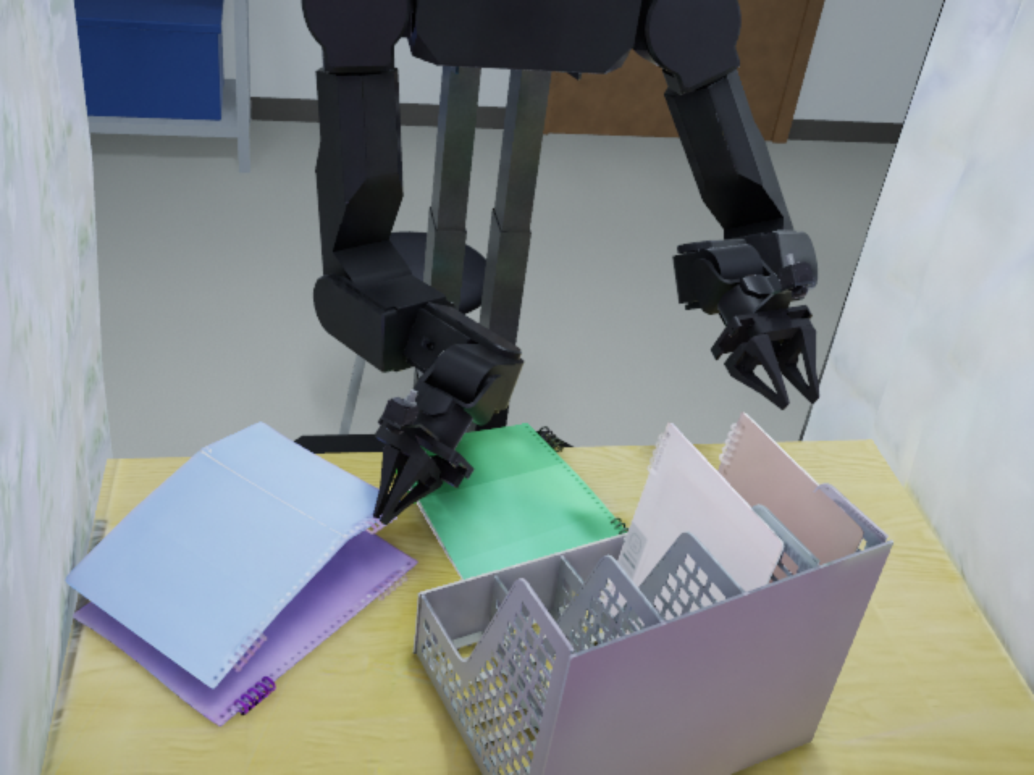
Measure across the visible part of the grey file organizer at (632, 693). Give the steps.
Actual span ≈ 40.3 cm
Edges: (447, 711), (867, 606)
Apparent span = √((867 − 447)² + (711 − 606)²) = 433 px
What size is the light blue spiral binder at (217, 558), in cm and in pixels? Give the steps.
Actual span ≈ 28.0 cm
Edges: (140, 636), (319, 457)
Apparent span = √((319 − 140)² + (636 − 457)²) = 253 px
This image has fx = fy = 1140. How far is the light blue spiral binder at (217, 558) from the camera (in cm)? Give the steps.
Depth = focal length × actual span ÷ apparent span = 1140 × 28.0 ÷ 253 = 126.2 cm
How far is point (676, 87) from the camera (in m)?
1.405
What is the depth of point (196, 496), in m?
1.214
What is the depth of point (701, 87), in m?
1.402
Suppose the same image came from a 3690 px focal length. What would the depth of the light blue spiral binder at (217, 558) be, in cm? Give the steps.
Depth = focal length × actual span ÷ apparent span = 3690 × 28.0 ÷ 253 = 408.4 cm
